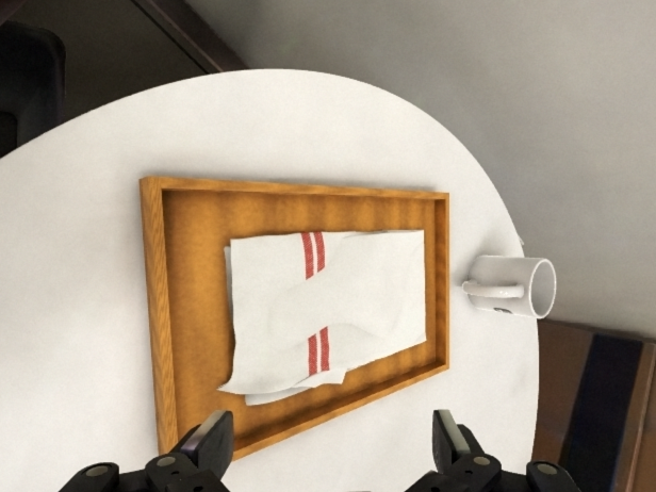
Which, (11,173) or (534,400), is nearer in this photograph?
(11,173)

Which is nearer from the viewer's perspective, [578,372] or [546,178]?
[546,178]

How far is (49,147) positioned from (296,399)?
0.284 meters

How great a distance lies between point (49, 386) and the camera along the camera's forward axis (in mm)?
279

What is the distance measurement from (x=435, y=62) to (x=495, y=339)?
1.727 ft

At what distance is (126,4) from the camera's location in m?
0.981

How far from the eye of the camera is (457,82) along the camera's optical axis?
781mm

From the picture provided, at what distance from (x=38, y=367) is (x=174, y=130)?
190 millimetres

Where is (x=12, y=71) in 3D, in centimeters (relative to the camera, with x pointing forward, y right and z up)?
(68.6, -49.8, 27.5)

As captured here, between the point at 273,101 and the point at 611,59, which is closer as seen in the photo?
the point at 273,101

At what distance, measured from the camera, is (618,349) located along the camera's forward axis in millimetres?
1269

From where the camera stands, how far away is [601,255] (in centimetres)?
102.3

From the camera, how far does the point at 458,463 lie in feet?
0.399

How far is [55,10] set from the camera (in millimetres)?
903

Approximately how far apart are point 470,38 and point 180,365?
2.256 ft

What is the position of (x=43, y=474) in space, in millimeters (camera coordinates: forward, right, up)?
(277, -189, -153)

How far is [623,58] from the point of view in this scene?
1.935 ft
